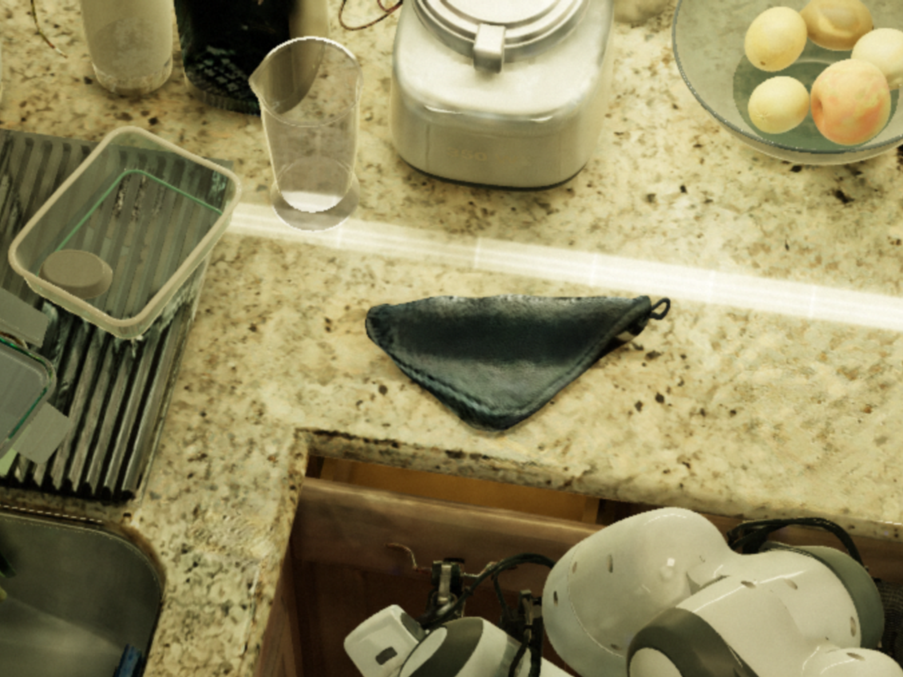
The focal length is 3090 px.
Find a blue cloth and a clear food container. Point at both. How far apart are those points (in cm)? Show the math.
Blue cloth: pixel (456, 363), depth ≈ 293.6 cm
Clear food container: pixel (87, 181), depth ≈ 302.5 cm
Offset across the image ≈ 40.4 cm
Depth offset = 302.5 - 293.6 = 8.9 cm
Distance = √(offset across the image² + depth offset²) = √(40.4² + 8.9²) = 41.4 cm
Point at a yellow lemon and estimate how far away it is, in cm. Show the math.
Location: (781, 94)
Opposite edges: (757, 127), (801, 83)
Size in pixels = √((801 - 757)² + (127 - 83)²) = 62 px
Actual size ≈ 6.1 cm
Distance = focal length · actual size / size in pixels = 3090 · 6.1 / 62 = 304.0 cm
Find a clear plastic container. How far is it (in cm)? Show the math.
Location: (312, 122)
Opposite edges: (264, 135), (358, 135)
Size in pixels = 358 - 264 = 94 px
Actual size ≈ 9.0 cm
Distance = focal length · actual size / size in pixels = 3090 · 9.0 / 94 = 295.9 cm
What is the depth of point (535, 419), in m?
2.923
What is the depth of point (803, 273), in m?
3.001
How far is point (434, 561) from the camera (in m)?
2.885
